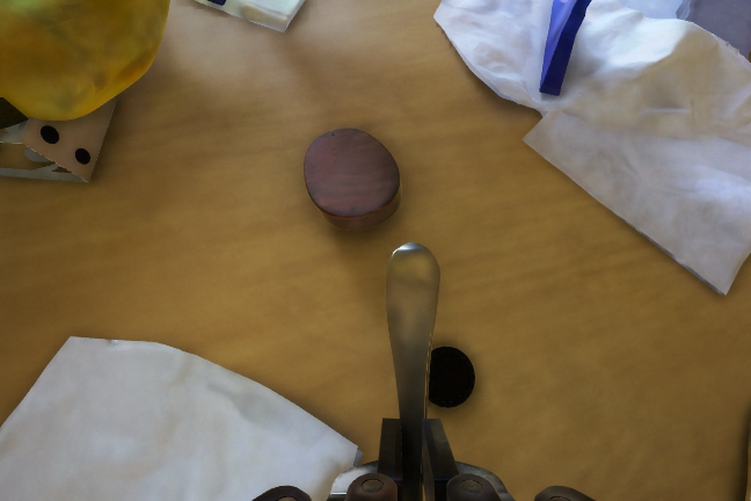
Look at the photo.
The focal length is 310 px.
| the brown disc at (350, 193) real width | 5.4 centimeters |
| the spoon at (418, 289) depth (from camera) | 12.8 centimeters |
| spatial distance the brown disc at (350, 193) to the white napkin at (650, 137) | 23.0 centimeters |
| the white napkin at (650, 137) camera distance | 22.8 centimeters |
